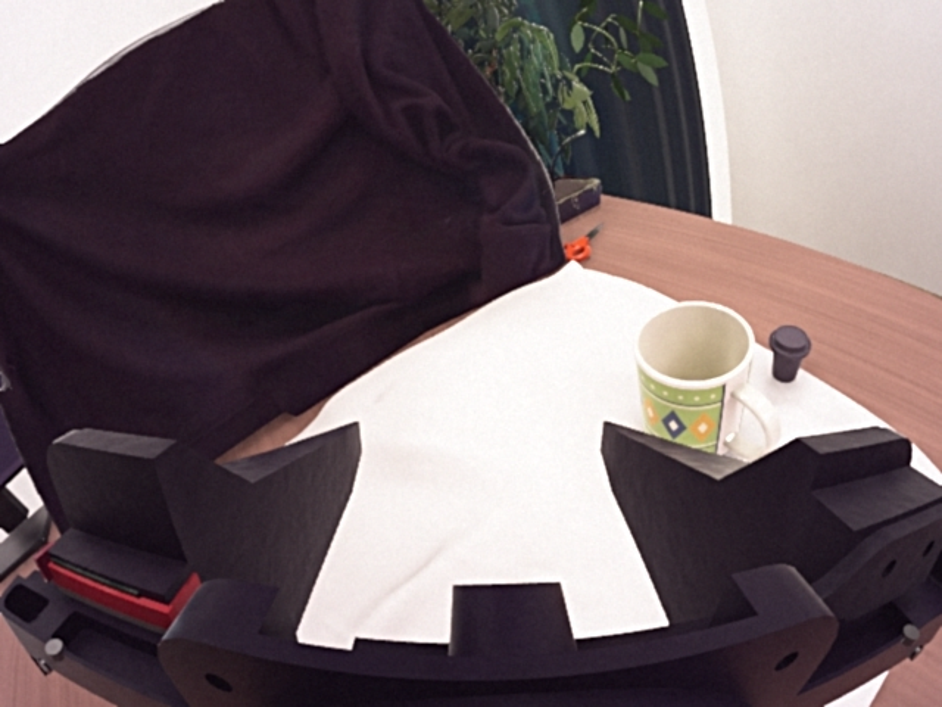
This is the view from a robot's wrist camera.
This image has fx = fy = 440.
To be level with the coffee cup at (699,396), the gripper must still advance 10.1 cm.
To be level with the small dark container at (785,371), the gripper must still advance 15.8 cm.
To be level with the spot at pixel (512,460), the gripper must still advance 17.8 cm.
To be level with the spot at pixel (682,282), the gripper must still advance 34.3 cm.
To be level with the spot at pixel (331,243), the gripper must still advance 34.0 cm.
To reach the spot at pixel (512,460), the hand has to go right.
